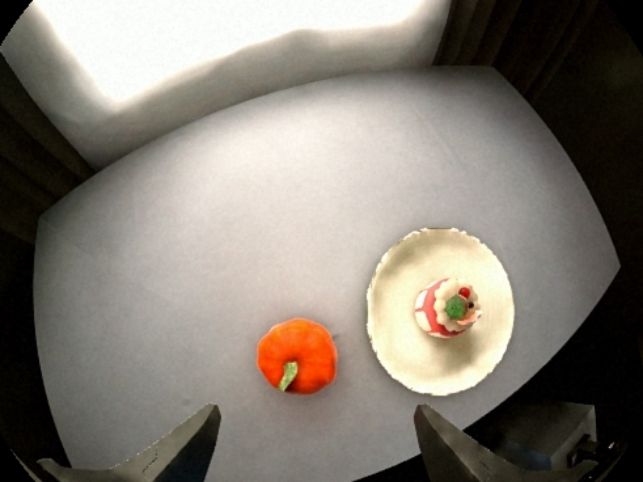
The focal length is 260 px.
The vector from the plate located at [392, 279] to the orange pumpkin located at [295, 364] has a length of 14.8 cm.
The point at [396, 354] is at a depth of 26.0 cm.
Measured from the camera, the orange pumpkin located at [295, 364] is 20.8 cm away.
